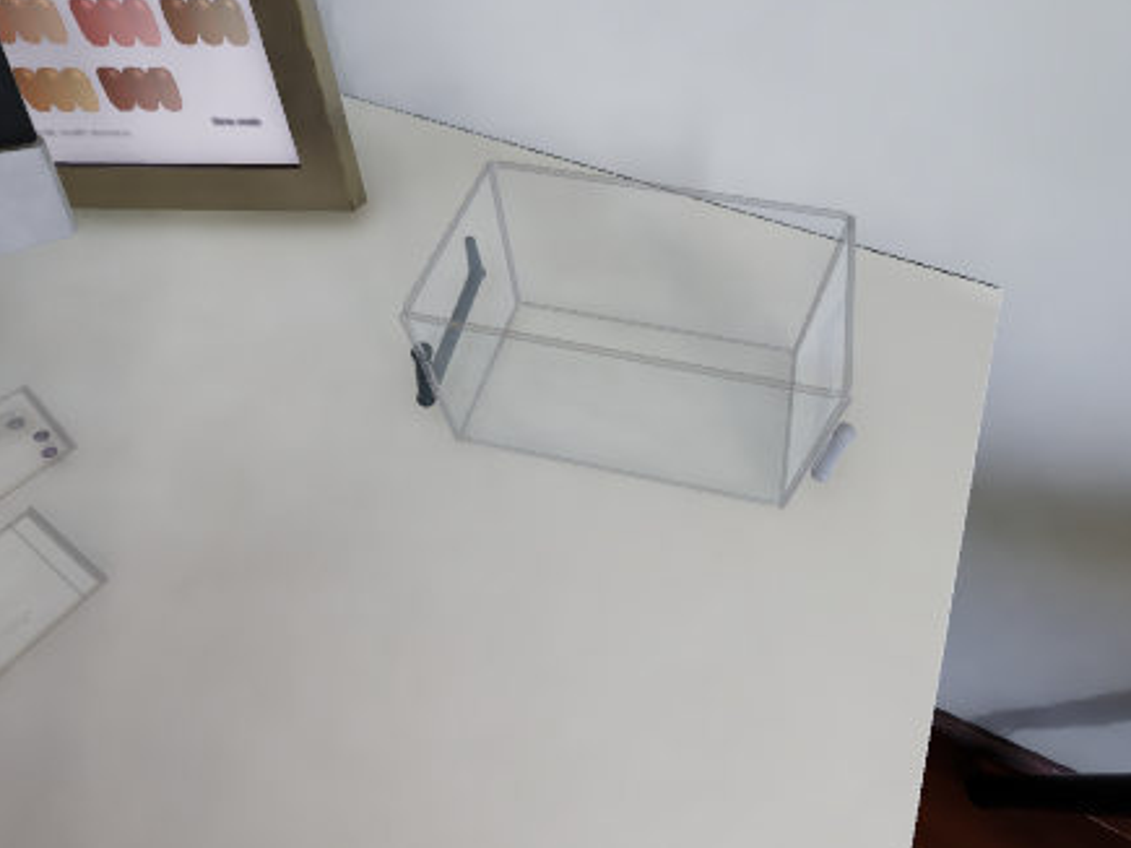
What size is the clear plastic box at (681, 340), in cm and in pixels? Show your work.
Real size ~ 14.2 cm
Edges: (406, 299), (852, 366)
Size in pixels = sqrt((852 - 406)**2 + (366 - 299)**2) = 451 px
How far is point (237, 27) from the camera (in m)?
0.254
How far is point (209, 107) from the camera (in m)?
0.275
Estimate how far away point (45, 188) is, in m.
0.122
